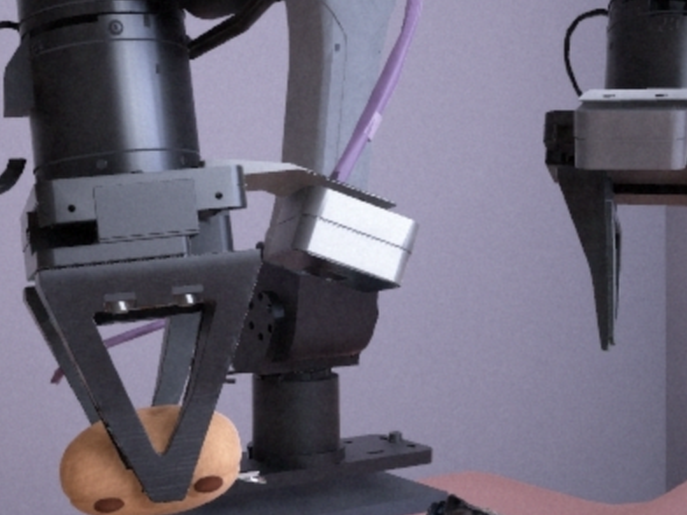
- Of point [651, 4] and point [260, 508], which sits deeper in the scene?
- Point [260, 508]
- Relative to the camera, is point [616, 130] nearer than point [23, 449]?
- Yes
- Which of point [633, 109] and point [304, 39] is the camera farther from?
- Point [304, 39]
